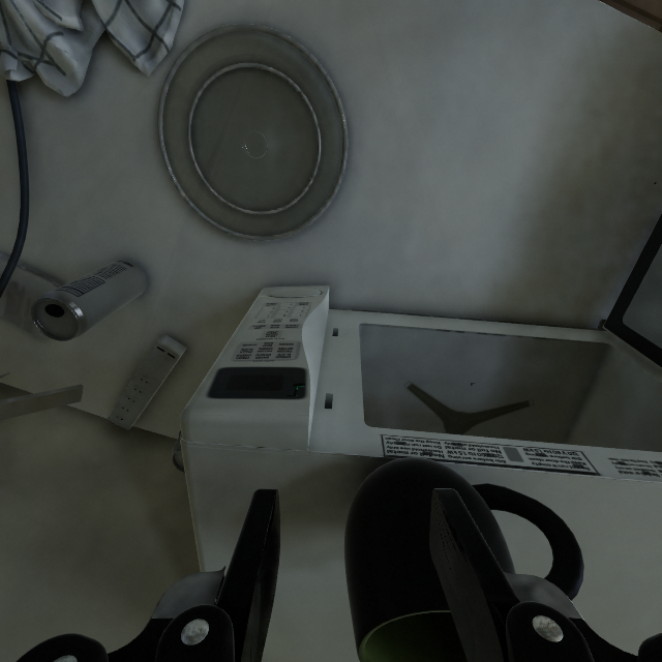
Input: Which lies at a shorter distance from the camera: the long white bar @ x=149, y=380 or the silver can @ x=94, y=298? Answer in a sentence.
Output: Comparing the long white bar @ x=149, y=380 and the silver can @ x=94, y=298, the smaller distance from the camera belongs to the silver can.
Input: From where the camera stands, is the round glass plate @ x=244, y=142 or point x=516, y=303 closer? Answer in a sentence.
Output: Of the round glass plate @ x=244, y=142 and point x=516, y=303, the one in front from the camera's view is the round glass plate @ x=244, y=142.
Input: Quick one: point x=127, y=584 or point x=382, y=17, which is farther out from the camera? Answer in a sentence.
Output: When point x=382, y=17 and point x=127, y=584 are compared by camera distance, the farther is point x=127, y=584.
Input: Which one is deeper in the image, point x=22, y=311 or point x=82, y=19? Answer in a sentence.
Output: Comparing how far point x=82, y=19 and point x=22, y=311 are from the camera, the farther is point x=22, y=311.
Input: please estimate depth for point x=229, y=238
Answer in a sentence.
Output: In camera coordinates, point x=229, y=238 has a depth of 51.9cm.
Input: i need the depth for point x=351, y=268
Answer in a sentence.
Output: Point x=351, y=268 appears at a camera distance of 53.0cm.
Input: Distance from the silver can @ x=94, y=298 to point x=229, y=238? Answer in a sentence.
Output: The distance of point x=229, y=238 from the silver can @ x=94, y=298 is about 18.6cm.
